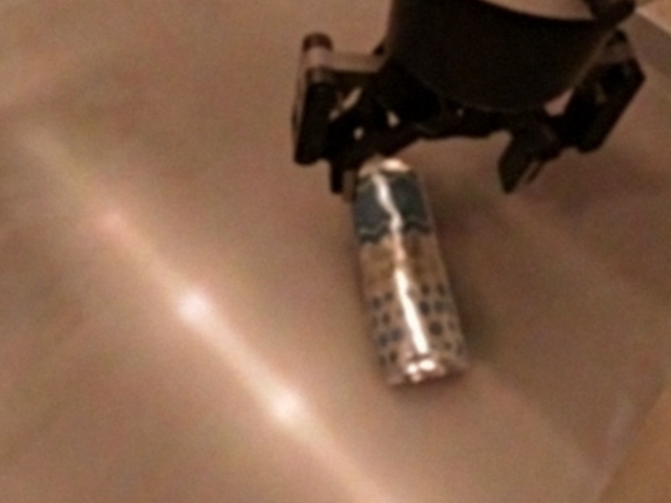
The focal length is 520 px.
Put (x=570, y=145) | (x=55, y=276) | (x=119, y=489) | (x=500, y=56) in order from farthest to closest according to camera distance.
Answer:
(x=55, y=276), (x=119, y=489), (x=570, y=145), (x=500, y=56)

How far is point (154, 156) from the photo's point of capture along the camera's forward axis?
1.291ft

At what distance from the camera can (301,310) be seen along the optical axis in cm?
35.5

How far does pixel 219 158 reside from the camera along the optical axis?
0.394 m

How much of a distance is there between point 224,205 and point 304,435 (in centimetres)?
16.5

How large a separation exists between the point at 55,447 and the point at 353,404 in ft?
0.568

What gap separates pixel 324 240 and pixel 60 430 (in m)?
0.193

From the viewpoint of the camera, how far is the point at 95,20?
44.0cm

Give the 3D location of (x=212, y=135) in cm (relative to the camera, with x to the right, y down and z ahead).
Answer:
(-9.4, -9.2, 40.1)

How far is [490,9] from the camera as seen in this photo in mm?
130

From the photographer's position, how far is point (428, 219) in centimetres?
33.2

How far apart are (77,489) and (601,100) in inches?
13.32

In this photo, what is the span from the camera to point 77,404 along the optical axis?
33.3 centimetres

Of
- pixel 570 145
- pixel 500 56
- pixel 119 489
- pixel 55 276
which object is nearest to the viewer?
pixel 500 56

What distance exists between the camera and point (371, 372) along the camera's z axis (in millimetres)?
341

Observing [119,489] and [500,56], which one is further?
[119,489]

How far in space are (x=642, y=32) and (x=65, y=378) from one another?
72.6cm

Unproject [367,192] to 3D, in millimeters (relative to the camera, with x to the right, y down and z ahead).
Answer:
(22, -39, 332)

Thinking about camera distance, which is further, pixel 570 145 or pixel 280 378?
pixel 280 378

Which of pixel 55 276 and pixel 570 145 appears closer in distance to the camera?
pixel 570 145

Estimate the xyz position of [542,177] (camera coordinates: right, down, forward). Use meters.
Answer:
(0.163, -0.060, 0.394)

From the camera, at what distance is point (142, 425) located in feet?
1.080

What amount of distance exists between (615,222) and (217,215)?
0.296 metres
